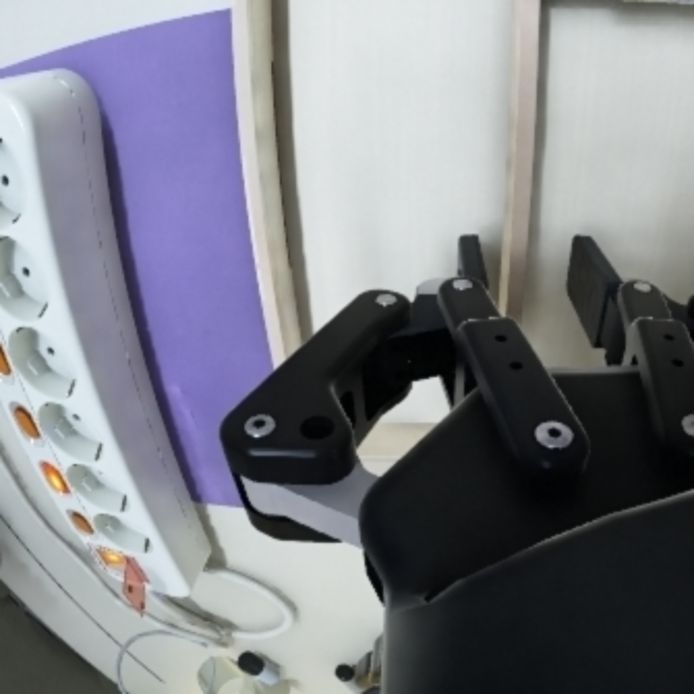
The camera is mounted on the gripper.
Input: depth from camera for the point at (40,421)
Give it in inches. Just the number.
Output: 9
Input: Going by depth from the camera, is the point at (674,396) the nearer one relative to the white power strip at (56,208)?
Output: yes
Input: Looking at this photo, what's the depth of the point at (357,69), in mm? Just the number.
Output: 152
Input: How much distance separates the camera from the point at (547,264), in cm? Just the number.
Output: 18
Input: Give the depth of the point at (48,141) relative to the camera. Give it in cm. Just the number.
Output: 15
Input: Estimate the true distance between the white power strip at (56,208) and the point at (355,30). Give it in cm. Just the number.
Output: 13
